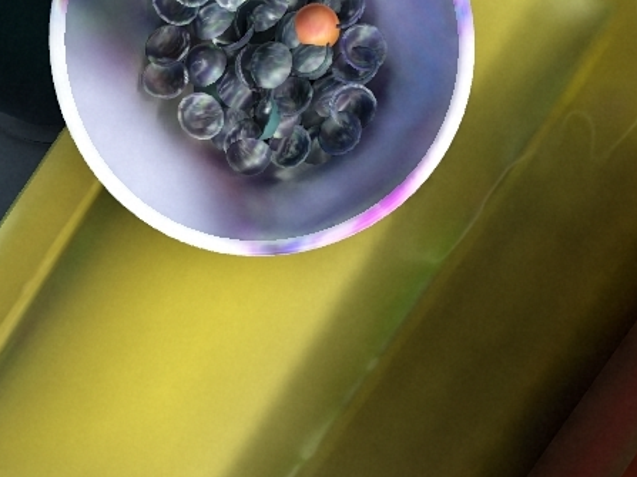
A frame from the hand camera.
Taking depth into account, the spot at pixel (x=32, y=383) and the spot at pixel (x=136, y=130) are 4.2 in apart.
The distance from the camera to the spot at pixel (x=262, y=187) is 9.2 in.
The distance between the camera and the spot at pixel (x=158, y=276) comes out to 9.8 in.
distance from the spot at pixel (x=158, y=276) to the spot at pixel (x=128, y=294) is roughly 0.5 in
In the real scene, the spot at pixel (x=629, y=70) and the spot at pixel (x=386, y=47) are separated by 3.7 in, point to point.
